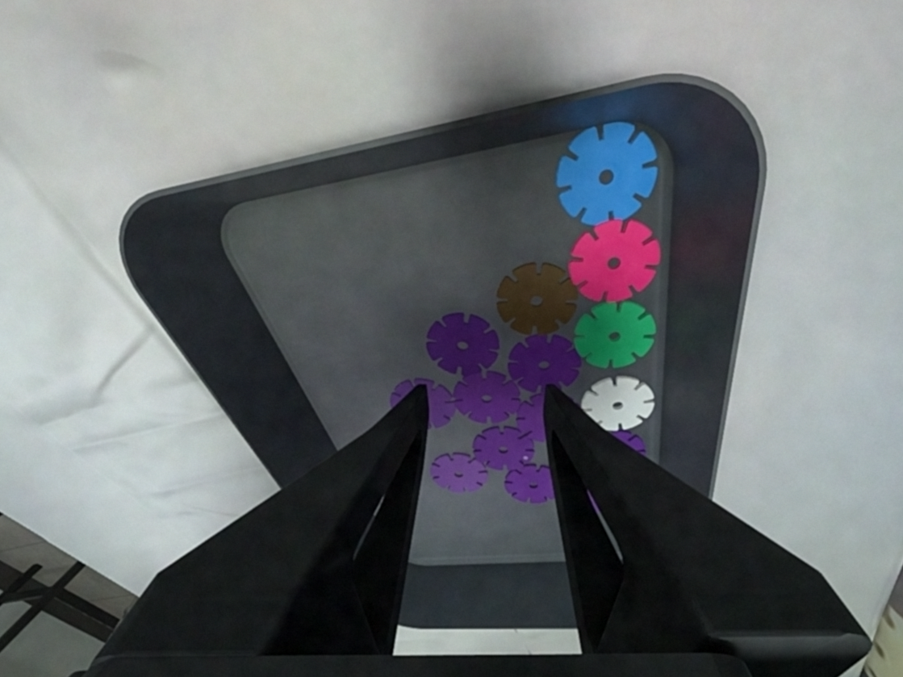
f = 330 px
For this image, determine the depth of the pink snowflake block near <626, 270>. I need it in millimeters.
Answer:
I'd say 126 millimeters.
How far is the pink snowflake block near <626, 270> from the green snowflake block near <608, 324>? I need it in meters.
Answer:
It comes to 0.024 meters.
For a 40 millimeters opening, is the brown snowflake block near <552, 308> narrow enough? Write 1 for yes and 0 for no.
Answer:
1
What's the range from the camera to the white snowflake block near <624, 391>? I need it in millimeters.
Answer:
Around 152 millimeters.
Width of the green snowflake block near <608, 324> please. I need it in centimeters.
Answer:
Probably around 3.3 centimeters.
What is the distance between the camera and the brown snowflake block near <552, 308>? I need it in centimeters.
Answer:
The brown snowflake block near <552, 308> sits about 13.6 centimeters away.
